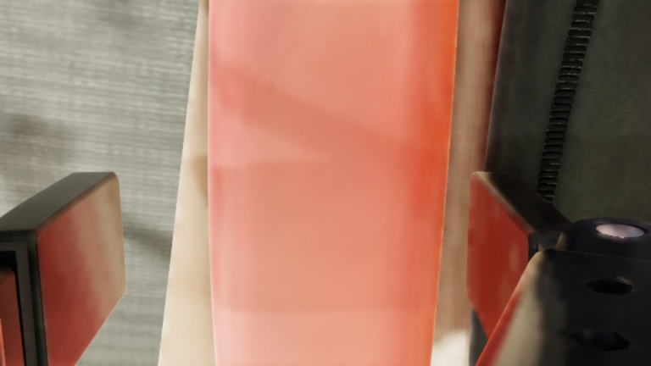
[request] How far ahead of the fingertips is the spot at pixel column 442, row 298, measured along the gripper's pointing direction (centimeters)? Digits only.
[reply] 3
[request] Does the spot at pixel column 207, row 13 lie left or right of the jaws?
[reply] left
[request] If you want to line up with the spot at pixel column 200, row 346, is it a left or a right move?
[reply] left
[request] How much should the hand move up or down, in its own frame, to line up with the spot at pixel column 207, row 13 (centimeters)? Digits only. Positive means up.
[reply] +4
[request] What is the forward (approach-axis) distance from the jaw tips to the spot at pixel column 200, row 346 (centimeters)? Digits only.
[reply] 3
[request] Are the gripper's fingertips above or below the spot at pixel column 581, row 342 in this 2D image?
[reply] above
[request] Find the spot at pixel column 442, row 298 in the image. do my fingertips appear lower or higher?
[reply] higher
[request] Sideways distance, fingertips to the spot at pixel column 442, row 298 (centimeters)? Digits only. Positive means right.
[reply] +3
